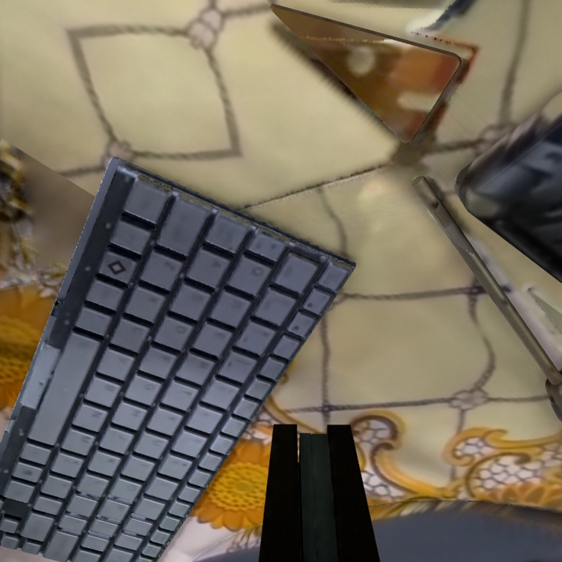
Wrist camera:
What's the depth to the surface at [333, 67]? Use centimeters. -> 22.0
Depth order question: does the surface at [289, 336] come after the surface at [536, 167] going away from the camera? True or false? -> True.
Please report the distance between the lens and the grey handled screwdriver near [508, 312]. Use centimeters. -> 27.5
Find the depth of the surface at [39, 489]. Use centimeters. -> 34.0
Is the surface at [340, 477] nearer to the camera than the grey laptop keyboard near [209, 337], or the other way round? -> surface at [340, 477]
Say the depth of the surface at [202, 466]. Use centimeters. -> 33.0
